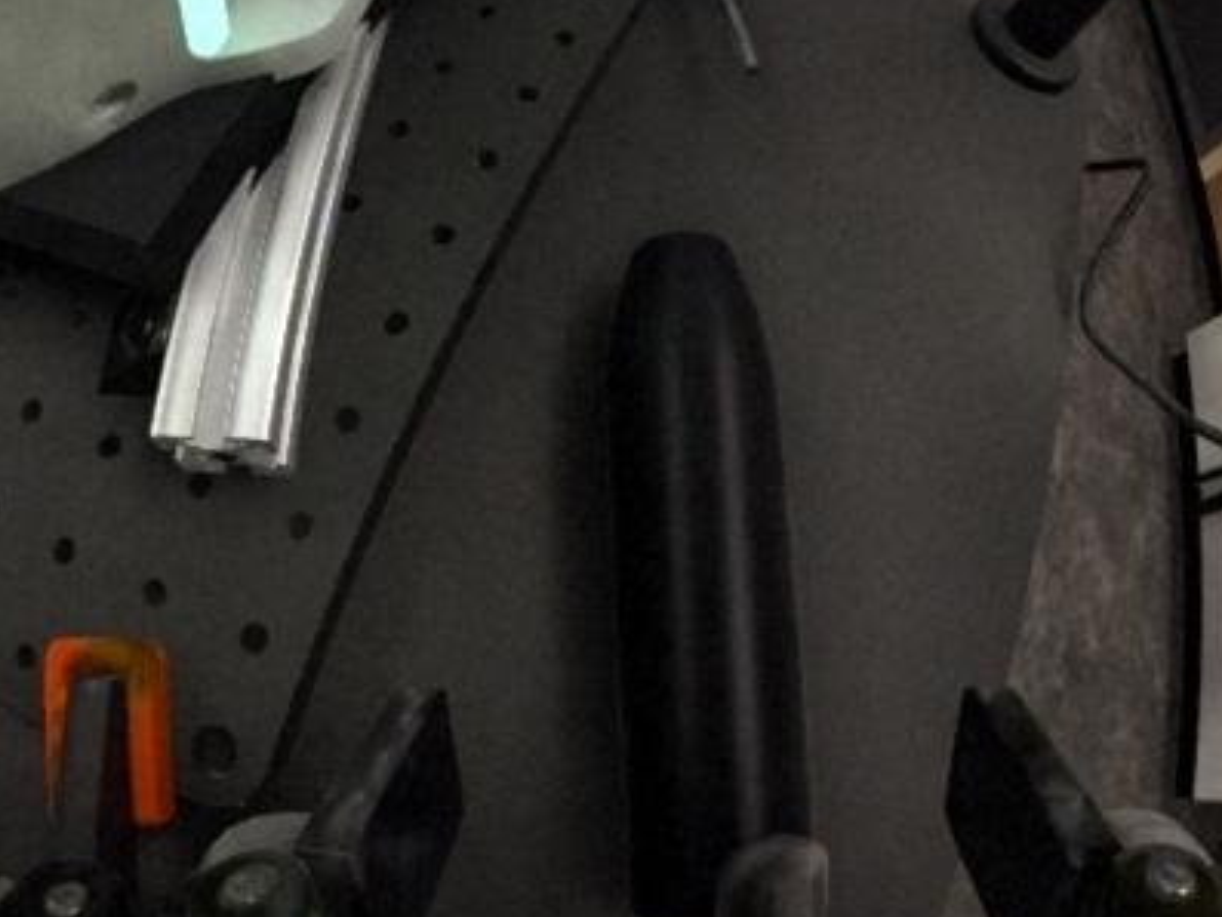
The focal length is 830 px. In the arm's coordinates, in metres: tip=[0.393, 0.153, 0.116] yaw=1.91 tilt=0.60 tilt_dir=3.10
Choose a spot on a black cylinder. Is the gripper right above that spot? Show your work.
Black cylinder: pixel (712, 746)
Going straight down, the gripper lands at: (641, 729)
Offset right in the image ~ 0.011 m
Offset up in the image ~ -0.004 m
Image right, in the arm's axes = (cos(yaw), sin(yaw)) = (cos(1.91), sin(1.91)) = (-0.333, 0.943)
Image up, in the arm's axes = (-sin(yaw), cos(yaw)) = (-0.943, -0.333)
Move = offset right * image right + offset up * image up = 0.011 * (-0.333, 0.943) + (-0.004) * (-0.943, -0.333) = (0.000, 0.012) m
Target = tip + move = (0.393, 0.153) + (0.000, 0.012) = (0.393, 0.165) m
Length of the move = sqrt(0.000**2 + 0.012**2) = 0.012 m
Lined up (within 0.02 m)? 0.012 < 0.02, so yes
